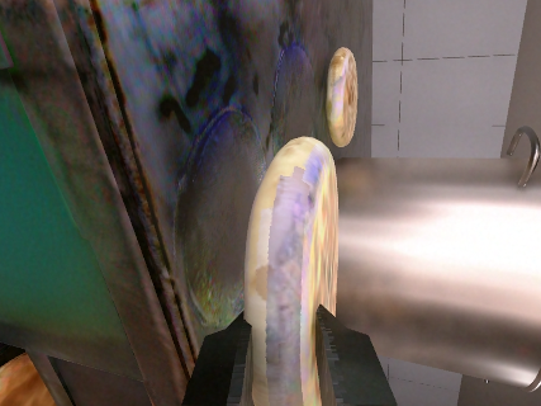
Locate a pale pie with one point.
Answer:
[284, 279]

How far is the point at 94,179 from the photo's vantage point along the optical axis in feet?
0.57

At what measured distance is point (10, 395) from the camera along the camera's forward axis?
1.074 ft

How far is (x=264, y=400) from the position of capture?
0.12m

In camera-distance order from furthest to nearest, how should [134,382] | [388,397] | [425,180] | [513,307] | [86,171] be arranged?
[425,180]
[513,307]
[134,382]
[86,171]
[388,397]

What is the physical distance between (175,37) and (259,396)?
15.9 cm

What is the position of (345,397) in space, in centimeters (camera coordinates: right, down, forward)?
(1.6, 4.1, 8.1)

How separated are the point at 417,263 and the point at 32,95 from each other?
1.224 ft

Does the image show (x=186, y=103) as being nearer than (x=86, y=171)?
No

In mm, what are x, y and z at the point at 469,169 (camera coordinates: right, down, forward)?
(234, -39, 452)

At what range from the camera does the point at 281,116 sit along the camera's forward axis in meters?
0.33

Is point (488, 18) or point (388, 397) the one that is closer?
point (388, 397)

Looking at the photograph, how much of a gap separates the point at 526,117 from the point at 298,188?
190.9 cm

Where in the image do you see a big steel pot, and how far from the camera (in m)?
(440,244), 0.407 m

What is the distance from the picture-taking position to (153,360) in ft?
0.76

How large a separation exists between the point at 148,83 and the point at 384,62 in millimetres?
1762

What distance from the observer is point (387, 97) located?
1801mm

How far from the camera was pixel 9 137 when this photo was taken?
0.18m

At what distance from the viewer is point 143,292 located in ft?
0.66
